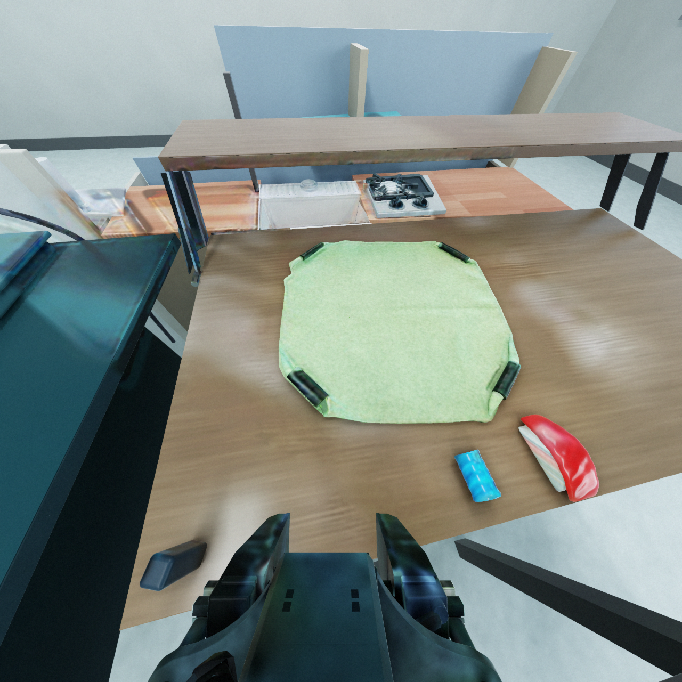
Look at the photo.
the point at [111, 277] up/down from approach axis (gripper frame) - 22cm up
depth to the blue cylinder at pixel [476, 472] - 19cm
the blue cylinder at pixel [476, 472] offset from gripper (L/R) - 12cm right
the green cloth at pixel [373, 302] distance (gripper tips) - 25cm
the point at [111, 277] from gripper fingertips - 43cm
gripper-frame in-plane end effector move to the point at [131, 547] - 30cm left, then 16cm down
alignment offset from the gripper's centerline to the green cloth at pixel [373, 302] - 5cm right, then 19cm up
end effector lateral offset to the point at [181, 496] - 13cm left
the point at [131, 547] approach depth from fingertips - 22cm
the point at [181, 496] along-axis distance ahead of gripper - 7cm
